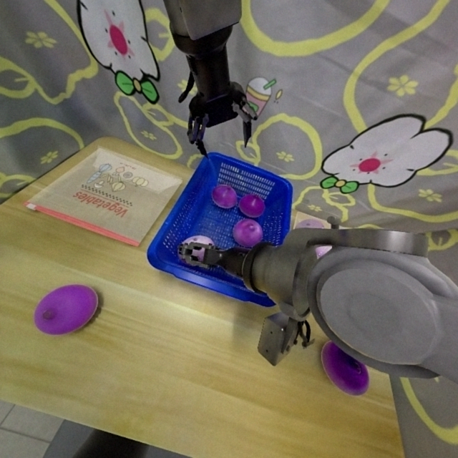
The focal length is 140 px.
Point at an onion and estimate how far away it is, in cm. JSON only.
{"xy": [247, 232], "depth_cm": 36.6}
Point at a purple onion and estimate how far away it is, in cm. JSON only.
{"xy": [255, 207], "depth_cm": 41.2}
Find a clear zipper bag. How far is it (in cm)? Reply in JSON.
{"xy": [112, 186], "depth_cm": 39.0}
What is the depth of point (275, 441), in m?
0.258
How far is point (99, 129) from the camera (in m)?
0.468
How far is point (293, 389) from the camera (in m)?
0.296
